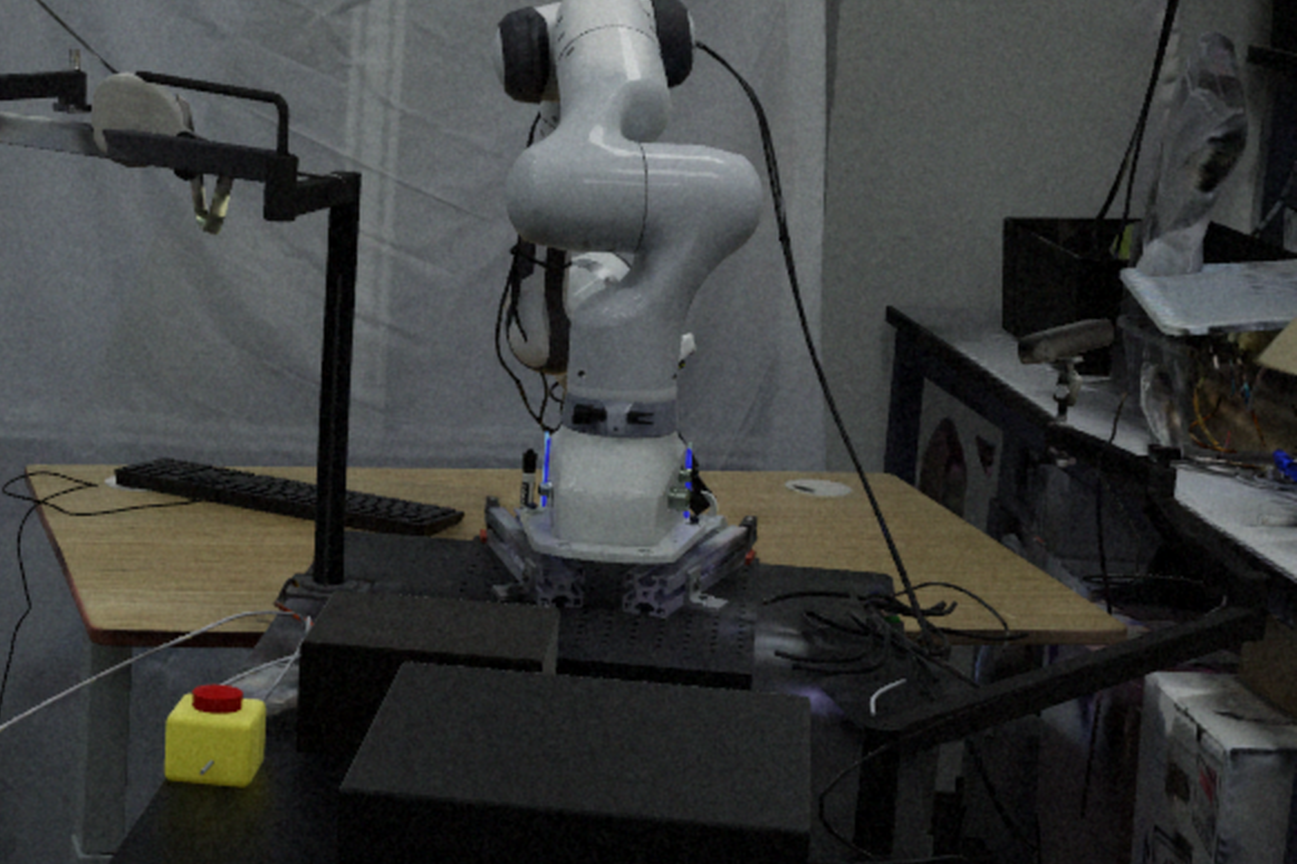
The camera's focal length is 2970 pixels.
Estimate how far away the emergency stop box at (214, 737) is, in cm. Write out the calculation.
Physical span ~ 7.7 cm
Edge pixels: (210, 783), (219, 685)
Apparent span = sqrt((219 - 210)**2 + (783 - 685)**2) = 98 px
Depth = focal length * physical span / apparent span = 2970 * 7.7 / 98 = 233.4 cm
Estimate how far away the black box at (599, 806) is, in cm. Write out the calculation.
Physical span ~ 32.7 cm
Edge pixels: (341, 784), (809, 825)
Apparent span = sqrt((809 - 341)**2 + (825 - 784)**2) = 470 px
Depth = focal length * physical span / apparent span = 2970 * 32.7 / 470 = 206.6 cm
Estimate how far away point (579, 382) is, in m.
2.95
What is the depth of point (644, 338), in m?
2.92
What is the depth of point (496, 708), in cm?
229.1
